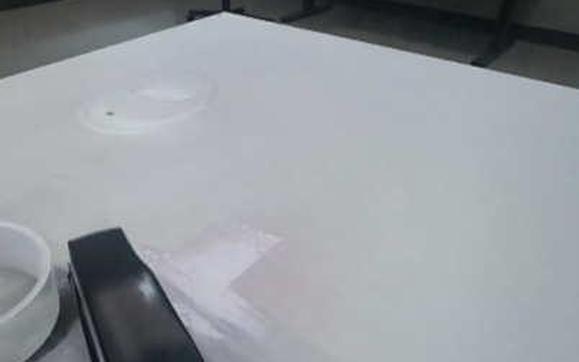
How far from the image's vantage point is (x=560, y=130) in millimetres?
545

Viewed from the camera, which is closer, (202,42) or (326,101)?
(326,101)

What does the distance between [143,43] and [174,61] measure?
0.09 m

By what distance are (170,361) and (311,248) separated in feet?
0.57

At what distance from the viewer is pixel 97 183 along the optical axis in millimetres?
390

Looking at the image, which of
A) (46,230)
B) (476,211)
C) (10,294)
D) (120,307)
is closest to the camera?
(120,307)

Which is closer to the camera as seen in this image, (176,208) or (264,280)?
(264,280)

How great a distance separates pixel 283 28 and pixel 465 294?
1.878ft

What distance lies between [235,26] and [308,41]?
12.5 centimetres

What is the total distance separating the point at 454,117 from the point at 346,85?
0.12 meters

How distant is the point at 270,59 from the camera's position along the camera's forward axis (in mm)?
668

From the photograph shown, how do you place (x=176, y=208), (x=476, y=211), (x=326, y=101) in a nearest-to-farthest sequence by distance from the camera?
(x=176, y=208) < (x=476, y=211) < (x=326, y=101)

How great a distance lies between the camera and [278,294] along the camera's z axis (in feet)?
1.02

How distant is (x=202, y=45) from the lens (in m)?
0.70

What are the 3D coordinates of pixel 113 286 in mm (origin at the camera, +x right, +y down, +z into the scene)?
(-81, 48, 227)

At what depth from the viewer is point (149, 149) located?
1.457 feet

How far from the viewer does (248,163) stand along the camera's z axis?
0.44m

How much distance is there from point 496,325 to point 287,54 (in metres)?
0.47

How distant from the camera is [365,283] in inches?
12.88

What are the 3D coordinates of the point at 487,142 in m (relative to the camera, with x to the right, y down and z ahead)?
(0.181, -0.037, 0.510)

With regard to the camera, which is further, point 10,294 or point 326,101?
point 326,101

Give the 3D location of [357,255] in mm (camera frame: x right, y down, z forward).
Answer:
(43, 49, 349)

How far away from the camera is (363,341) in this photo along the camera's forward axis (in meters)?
0.29
